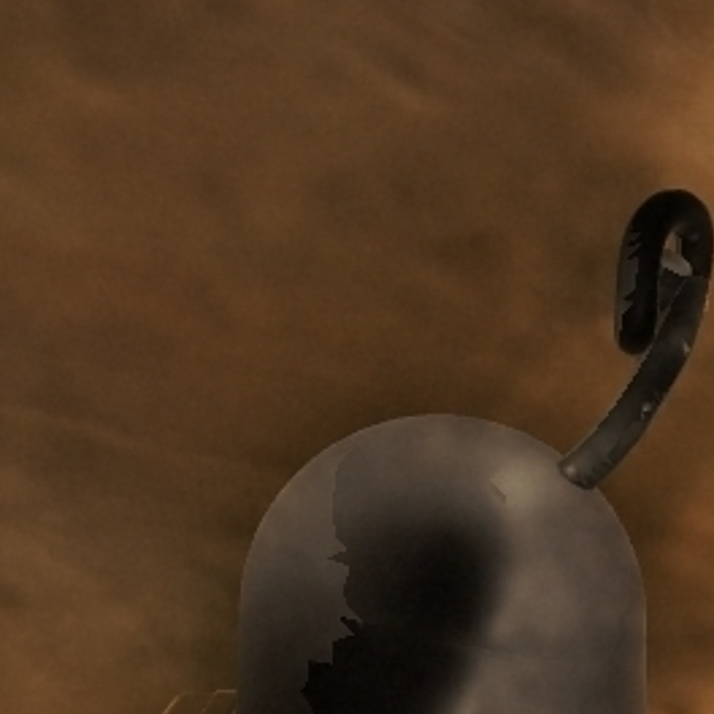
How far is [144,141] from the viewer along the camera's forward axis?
11.1cm

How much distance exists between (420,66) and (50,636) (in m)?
0.066

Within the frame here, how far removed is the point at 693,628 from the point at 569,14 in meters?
0.066

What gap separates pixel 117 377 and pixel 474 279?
0.034 meters

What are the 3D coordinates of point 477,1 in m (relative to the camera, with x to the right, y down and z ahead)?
(0.010, -0.030, 0.110)

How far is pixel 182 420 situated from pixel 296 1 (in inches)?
1.54

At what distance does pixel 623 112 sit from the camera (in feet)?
0.376

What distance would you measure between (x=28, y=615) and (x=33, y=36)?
55mm

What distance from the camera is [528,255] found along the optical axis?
118mm

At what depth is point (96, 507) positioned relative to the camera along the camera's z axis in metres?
0.122

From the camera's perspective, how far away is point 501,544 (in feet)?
0.277

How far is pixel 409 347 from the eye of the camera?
120mm

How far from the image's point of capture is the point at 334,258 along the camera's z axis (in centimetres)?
11.6

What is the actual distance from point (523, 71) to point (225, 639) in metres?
0.063

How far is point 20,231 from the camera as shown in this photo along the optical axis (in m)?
0.112

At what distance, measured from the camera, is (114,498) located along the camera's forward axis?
0.399 ft

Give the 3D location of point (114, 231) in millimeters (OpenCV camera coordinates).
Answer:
(-21, -11, 113)

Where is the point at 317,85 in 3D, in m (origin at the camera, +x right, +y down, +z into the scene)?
(-0.003, -0.023, 0.111)
